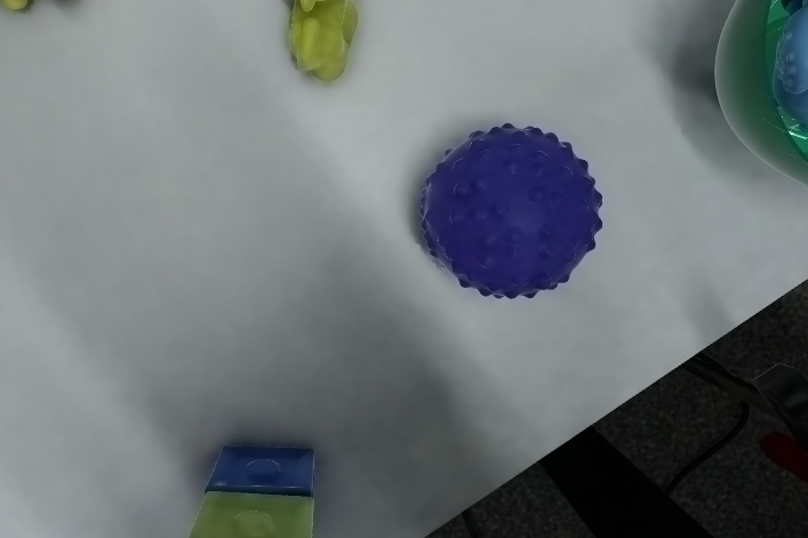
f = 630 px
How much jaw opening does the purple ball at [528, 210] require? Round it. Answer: Approximately 8 centimeters.
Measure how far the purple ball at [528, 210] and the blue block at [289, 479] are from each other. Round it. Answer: Straight line: 19 centimeters.
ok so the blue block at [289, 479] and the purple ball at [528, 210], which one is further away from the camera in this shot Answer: My answer is the blue block.
